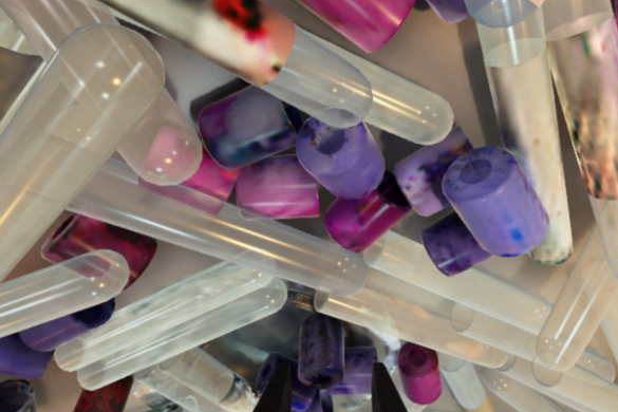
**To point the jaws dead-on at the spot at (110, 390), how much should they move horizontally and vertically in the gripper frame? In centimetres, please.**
Left by 7.9 cm, down by 2.1 cm

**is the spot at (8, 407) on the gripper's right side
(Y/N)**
N

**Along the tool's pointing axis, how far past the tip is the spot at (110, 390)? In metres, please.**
Roughly 0.009 m

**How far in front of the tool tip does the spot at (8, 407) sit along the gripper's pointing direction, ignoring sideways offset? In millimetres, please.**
Roughly 6 mm

